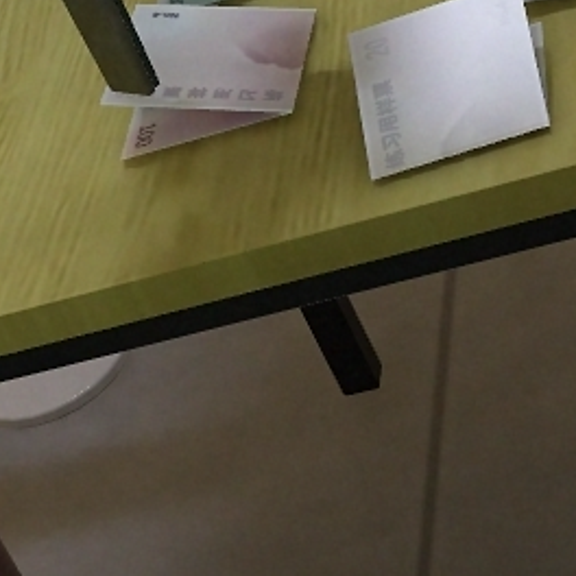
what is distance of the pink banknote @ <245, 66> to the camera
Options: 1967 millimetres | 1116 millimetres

1116 millimetres

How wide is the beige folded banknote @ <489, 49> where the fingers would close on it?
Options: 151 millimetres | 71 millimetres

71 millimetres

